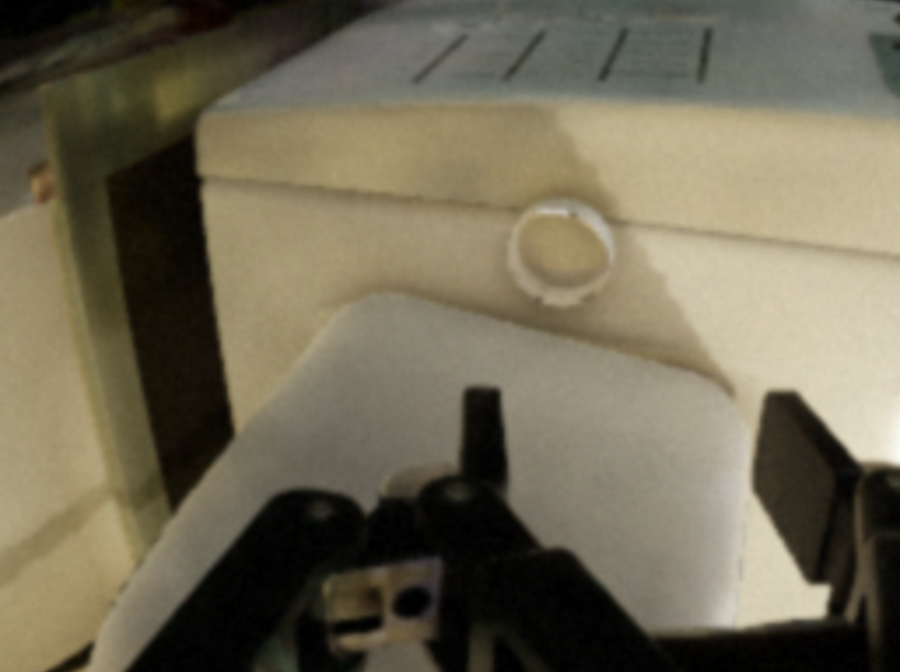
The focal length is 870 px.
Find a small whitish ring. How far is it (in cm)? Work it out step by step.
Pixel: (544, 236)
Edges: (505, 252), (611, 252)
Span in the image = 611 − 505 = 106 px
Real span ≈ 3.5 cm
Depth = focal length × real span ÷ span in the image = 870 × 3.5 ÷ 106 = 28.7 cm
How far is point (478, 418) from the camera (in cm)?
14.4
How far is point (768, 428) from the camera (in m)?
0.158
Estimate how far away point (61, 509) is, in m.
0.413
